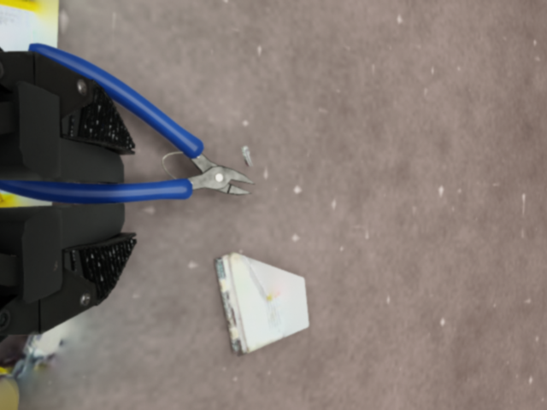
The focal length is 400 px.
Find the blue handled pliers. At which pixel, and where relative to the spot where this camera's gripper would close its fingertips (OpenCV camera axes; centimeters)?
(123, 97), offset (0.6, -4.5, -0.5)

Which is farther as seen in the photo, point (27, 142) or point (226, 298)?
point (226, 298)

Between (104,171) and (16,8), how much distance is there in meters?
0.092

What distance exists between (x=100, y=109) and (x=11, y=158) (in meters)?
0.053

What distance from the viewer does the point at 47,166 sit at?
4.74 inches

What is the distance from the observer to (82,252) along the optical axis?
14.2 centimetres

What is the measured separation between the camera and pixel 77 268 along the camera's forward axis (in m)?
0.141

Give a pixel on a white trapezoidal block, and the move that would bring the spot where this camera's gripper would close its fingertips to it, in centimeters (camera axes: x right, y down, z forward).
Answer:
(253, 284), offset (6.4, 5.5, 5.8)

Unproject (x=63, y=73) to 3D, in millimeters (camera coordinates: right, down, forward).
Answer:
(-70, -43, 131)

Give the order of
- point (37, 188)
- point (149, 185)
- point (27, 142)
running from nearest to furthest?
point (27, 142)
point (37, 188)
point (149, 185)

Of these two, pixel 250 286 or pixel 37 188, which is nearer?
pixel 37 188

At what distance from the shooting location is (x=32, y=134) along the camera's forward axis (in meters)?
0.114

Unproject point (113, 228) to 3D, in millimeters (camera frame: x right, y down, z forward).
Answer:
(-72, 11, 178)

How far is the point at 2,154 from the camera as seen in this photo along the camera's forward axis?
0.110 m

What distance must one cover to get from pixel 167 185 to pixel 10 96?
95 millimetres

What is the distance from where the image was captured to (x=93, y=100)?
5.90 inches

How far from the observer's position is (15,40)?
18.4cm

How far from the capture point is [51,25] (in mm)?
191

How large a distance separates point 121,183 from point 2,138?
0.082 m
